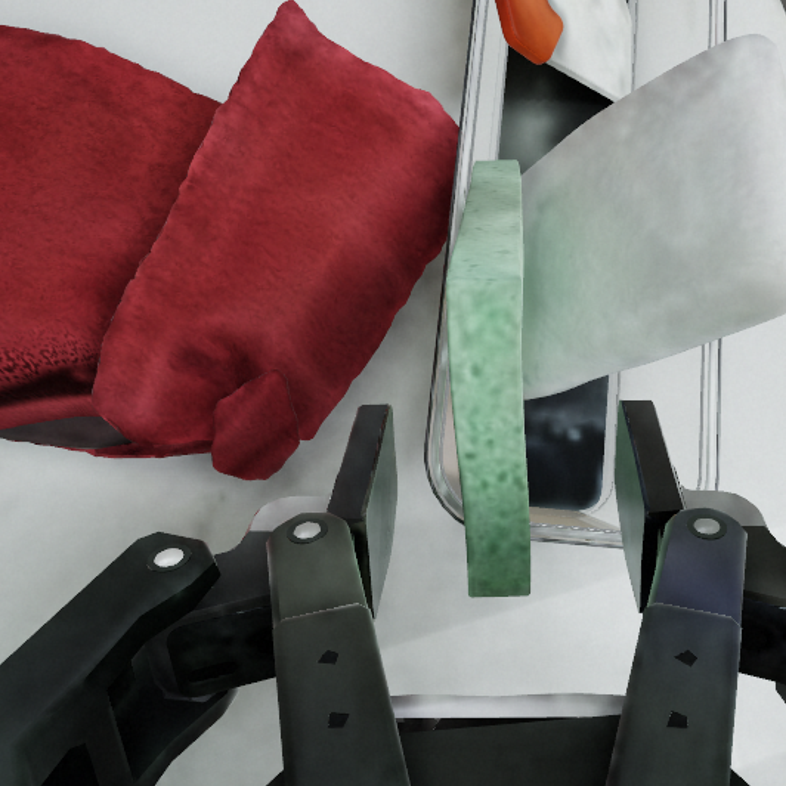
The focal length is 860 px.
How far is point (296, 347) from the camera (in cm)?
23.0
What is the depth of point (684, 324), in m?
0.203
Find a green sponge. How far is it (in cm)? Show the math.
Location: (486, 507)
Opposite edges: (449, 379), (521, 378)
Apparent size = sqrt((521 - 449)^2 + (379 - 378)^2) = 72 px
True size: about 1.3 cm
Distance = focal length * true size / apparent size = 860 * 1.3 / 72 = 15.5 cm
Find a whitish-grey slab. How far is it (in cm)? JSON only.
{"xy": [701, 216], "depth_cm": 19.8}
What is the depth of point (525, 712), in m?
0.101
